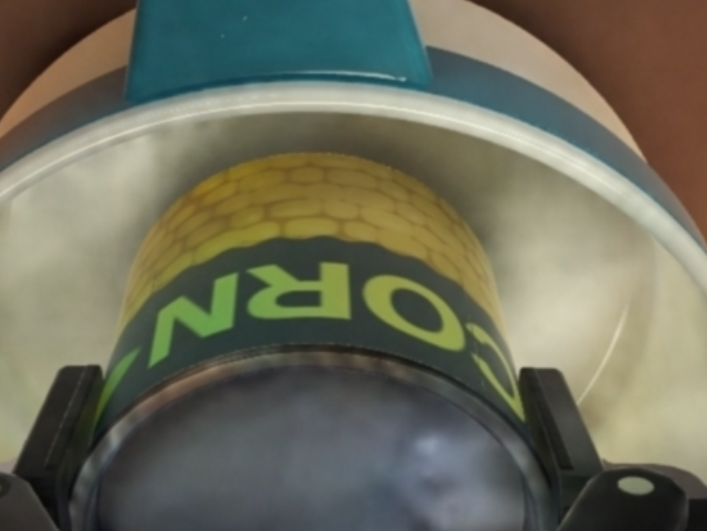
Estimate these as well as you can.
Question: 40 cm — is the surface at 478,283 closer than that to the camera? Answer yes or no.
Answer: Yes

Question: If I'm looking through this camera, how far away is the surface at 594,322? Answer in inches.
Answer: Approximately 9 in

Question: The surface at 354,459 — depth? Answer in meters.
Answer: Approximately 0.17 m

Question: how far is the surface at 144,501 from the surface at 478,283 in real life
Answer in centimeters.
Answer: Approximately 6 cm

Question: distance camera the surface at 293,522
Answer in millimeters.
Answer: Approximately 178 mm

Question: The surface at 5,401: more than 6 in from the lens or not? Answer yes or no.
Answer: Yes

